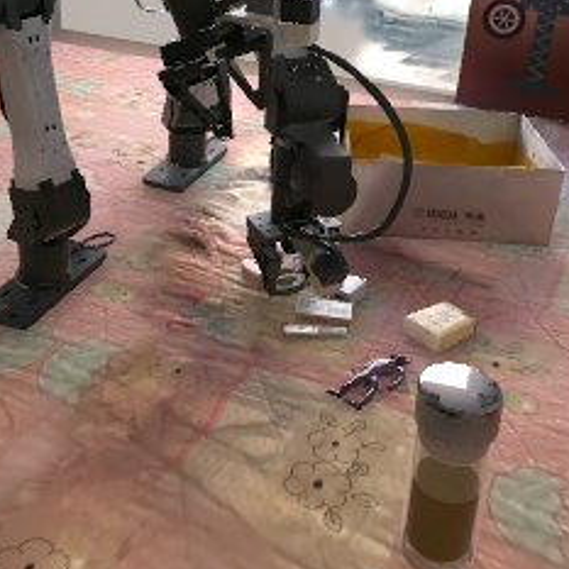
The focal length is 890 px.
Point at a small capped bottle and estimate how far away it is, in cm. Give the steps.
Position in the image: (431, 538)
Edges: (404, 498), (483, 512)
Apparent span = √((483 - 404)² + (512 - 498)²) = 80 px
True span ≈ 6.4 cm
Depth = focal length × true span / apparent span = 890 × 6.4 / 80 = 71.2 cm
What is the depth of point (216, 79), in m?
0.805
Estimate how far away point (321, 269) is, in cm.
99.8
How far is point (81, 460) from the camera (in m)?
0.854
